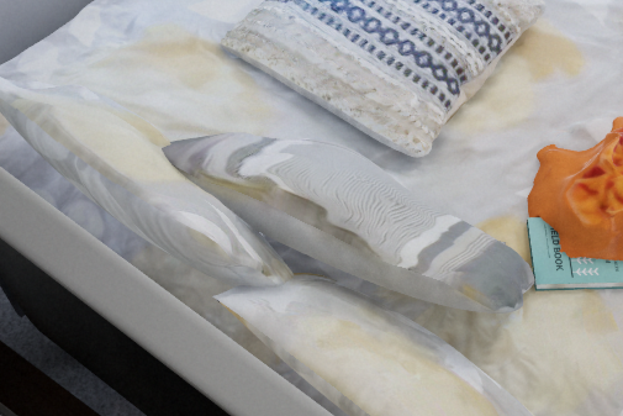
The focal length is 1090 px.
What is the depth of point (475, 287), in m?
1.749
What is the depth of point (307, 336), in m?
1.703
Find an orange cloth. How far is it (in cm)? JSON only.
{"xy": [579, 188], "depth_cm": 203.0}
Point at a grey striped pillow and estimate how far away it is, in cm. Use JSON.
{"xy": [315, 220], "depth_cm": 179.4}
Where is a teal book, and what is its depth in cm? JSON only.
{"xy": [560, 268], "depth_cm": 202.7}
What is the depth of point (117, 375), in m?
2.515
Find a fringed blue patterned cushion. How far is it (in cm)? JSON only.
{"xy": [392, 36], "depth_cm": 217.6}
